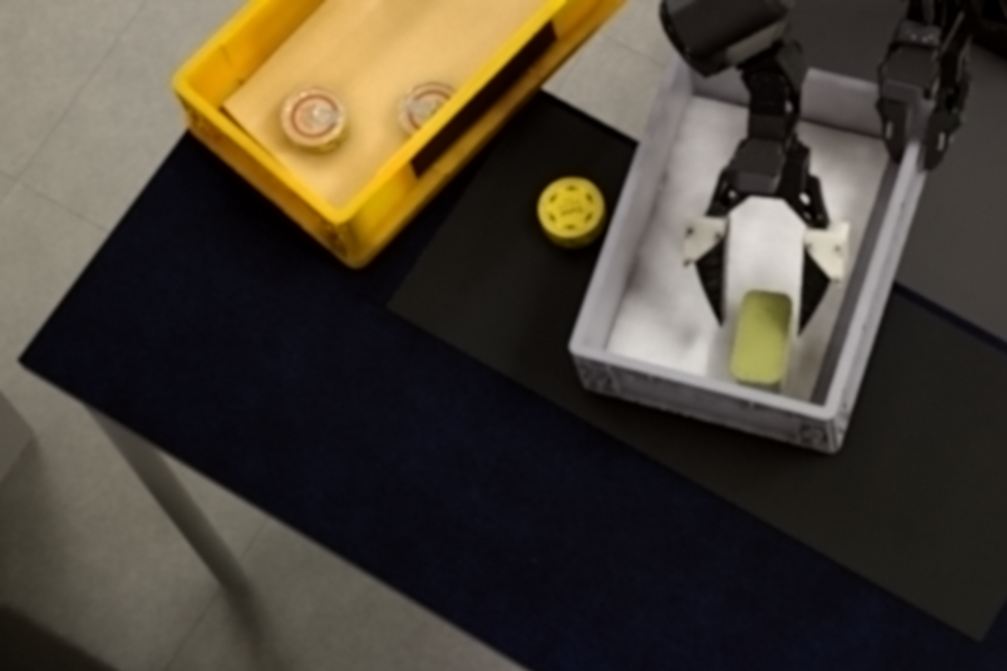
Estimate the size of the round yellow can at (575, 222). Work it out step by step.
True size ≈ 7.8 cm
Opposite edges: (561, 180), (583, 245)
Size in the image = √((583 − 561)² + (245 − 180)²) = 69 px
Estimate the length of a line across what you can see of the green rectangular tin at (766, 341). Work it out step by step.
True size ≈ 6.4 cm
Opposite edges: (735, 336), (790, 345)
Size in the image = √((790 − 735)² + (345 − 336)²) = 56 px
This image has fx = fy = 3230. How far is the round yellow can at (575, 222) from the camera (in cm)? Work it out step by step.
Depth = focal length × true size ÷ size in the image = 3230 × 7.8 ÷ 69 = 365.1 cm
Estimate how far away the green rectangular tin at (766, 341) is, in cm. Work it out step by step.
Depth = focal length × true size ÷ size in the image = 3230 × 6.4 ÷ 56 = 369.1 cm
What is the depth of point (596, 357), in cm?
345.8
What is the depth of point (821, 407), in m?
3.418
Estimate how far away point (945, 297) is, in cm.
410.3
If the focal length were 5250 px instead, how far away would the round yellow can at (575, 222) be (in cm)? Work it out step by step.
Depth = focal length × true size ÷ size in the image = 5250 × 7.8 ÷ 69 = 593.5 cm
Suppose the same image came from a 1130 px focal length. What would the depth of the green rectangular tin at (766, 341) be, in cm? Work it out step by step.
Depth = focal length × true size ÷ size in the image = 1130 × 6.4 ÷ 56 = 129.1 cm
